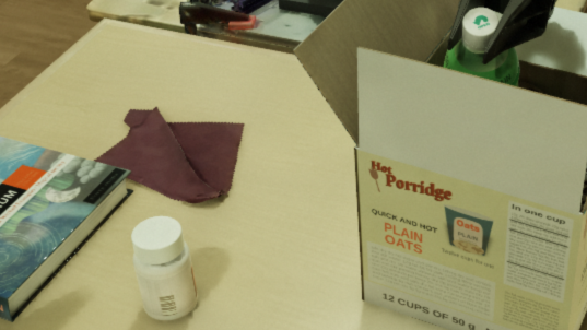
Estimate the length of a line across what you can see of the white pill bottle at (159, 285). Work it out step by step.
Physical size: about 4.9 cm
Opposite edges: (140, 290), (194, 277)
Size in the image = sqrt((194 - 140)^2 + (290 - 277)^2) = 56 px
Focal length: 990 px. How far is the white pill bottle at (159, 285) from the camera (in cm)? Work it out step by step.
Distance from the camera = focal length * physical size / size in the image = 990 * 4.9 / 56 = 86.6 cm
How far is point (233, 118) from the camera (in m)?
1.175
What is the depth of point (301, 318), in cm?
92.6
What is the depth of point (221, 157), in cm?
111.2
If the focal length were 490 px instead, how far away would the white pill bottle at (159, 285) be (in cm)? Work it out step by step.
Distance from the camera = focal length * physical size / size in the image = 490 * 4.9 / 56 = 42.9 cm
